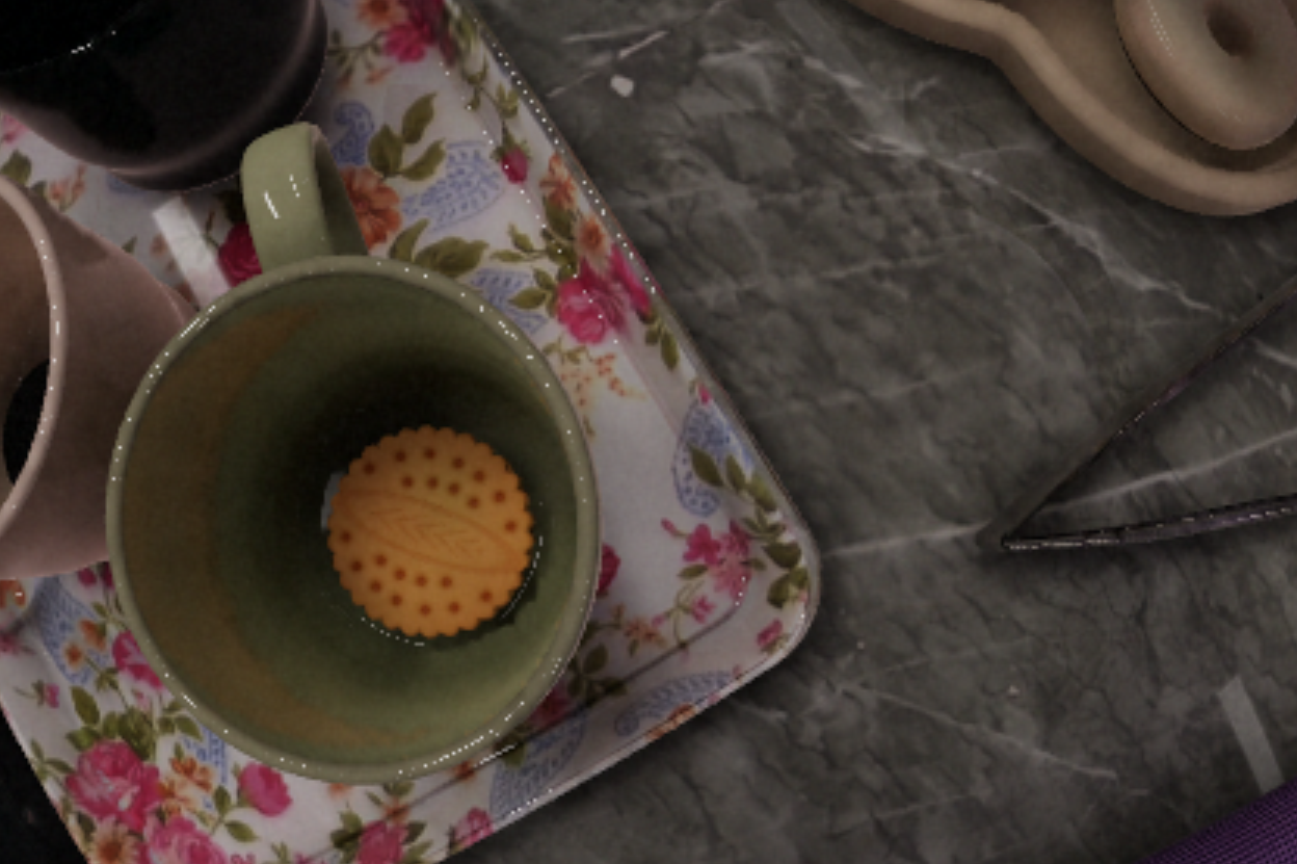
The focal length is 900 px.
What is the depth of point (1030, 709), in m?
0.231
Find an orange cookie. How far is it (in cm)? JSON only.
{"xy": [462, 534], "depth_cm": 20.6}
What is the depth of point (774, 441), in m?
0.233
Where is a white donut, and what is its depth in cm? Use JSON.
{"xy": [1233, 38], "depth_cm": 22.5}
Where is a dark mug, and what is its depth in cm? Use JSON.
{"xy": [120, 48], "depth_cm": 14.7}
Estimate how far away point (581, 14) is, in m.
0.239
